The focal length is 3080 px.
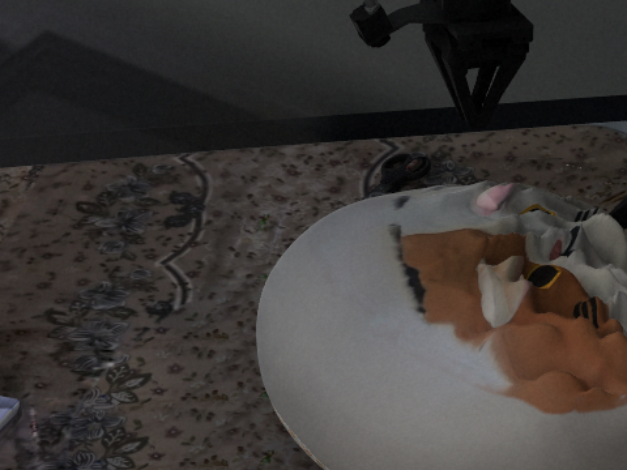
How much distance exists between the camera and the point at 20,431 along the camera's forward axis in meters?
2.331

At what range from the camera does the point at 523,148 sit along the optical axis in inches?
105.53

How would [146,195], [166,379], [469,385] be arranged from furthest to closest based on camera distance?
[146,195]
[166,379]
[469,385]

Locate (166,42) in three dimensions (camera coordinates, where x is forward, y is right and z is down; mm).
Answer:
(3806, -181, -238)

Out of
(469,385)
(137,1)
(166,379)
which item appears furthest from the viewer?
(137,1)

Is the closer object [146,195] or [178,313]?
[178,313]

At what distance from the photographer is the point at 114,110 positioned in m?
3.849

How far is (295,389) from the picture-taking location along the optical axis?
2.165m

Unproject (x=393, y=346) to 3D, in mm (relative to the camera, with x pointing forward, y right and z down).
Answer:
(2120, 55, 77)

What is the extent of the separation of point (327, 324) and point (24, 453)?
29.3cm

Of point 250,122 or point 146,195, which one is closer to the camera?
point 146,195

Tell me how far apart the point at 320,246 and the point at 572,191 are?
18.05 inches

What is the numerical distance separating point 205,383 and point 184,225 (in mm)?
256

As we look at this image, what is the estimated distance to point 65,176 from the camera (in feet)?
8.822

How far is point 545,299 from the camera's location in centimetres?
213.1

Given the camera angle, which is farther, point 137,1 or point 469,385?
point 137,1

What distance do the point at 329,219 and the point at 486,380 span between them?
0.700 feet

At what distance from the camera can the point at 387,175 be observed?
2636mm

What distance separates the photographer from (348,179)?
2.651 m

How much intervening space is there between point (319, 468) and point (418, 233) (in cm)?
20.2

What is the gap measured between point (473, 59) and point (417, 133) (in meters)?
1.377

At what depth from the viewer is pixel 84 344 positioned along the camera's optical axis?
95.98 inches

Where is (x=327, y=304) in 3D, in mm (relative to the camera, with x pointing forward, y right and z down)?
(2154, 10, 49)
